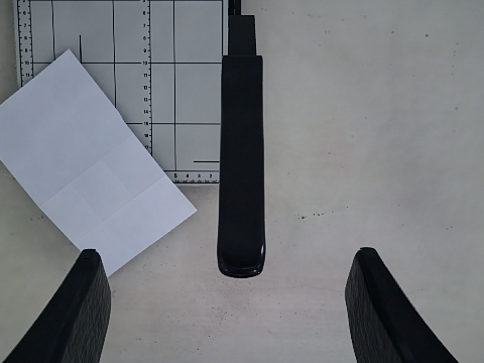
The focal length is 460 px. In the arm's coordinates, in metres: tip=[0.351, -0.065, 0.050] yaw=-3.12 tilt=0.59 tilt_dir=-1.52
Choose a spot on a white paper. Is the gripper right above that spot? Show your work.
White paper: pixel (58, 115)
Going straight down, the gripper lands at: (229, 244)
Gap right in the picture ≈ -0.147 m
Gap up in the picture ≈ 0.048 m
Picture right, in the arm's axes = (cos(yaw), sin(yaw)) = (cos(-3.12), sin(-3.12)) = (-1.000, -0.022)
Picture up, in the arm's axes = (-sin(yaw), cos(yaw)) = (0.022, -1.000)
Move = gap right · picture right + gap up · picture up = -0.147 · (-1.000, -0.022) + 0.048 · (0.022, -1.000) = (0.148, -0.045) m
Goal = tip + move = (0.351, -0.065) + (0.148, -0.045) = (0.499, -0.110) m
Length of the move = √(0.148² + (-0.045)²) = 0.155 m
Lined up (within 0.02 m)? 0.155 ≥ 0.02, so no
